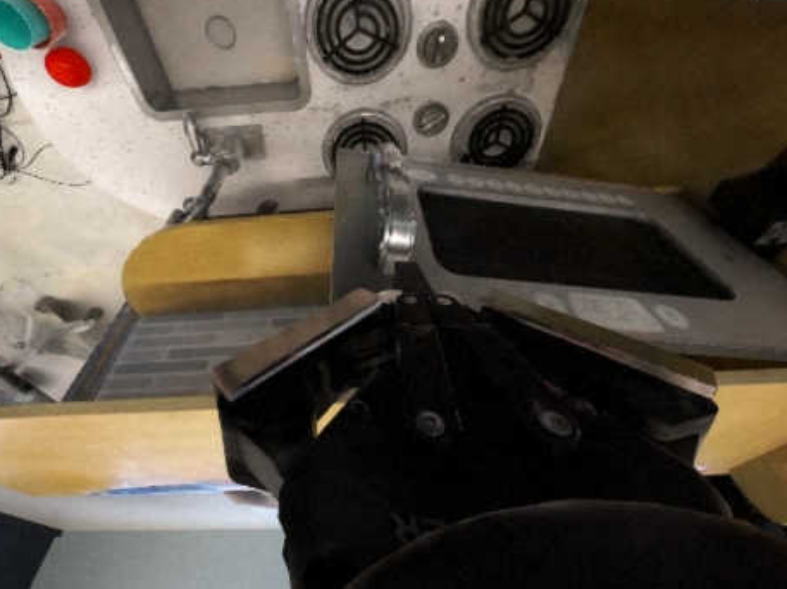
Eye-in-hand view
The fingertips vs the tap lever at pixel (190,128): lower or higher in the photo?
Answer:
The fingertips are lower in the photo.
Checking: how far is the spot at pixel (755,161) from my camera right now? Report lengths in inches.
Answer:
Roughly 10 in.
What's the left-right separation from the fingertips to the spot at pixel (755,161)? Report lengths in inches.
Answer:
Probably 11 in right.
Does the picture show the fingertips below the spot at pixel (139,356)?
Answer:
No.
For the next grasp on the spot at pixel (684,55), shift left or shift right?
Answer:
That's right.
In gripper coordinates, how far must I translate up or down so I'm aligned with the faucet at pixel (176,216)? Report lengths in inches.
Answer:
The gripper should go 2 in down.
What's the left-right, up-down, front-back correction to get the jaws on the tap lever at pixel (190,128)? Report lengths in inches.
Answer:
10 in left, 2 in up and 14 in forward.
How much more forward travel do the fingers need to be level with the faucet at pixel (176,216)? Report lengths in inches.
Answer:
Estimated 11 in.
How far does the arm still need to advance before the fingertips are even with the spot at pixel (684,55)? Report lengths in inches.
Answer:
7 in in the pointing direction.
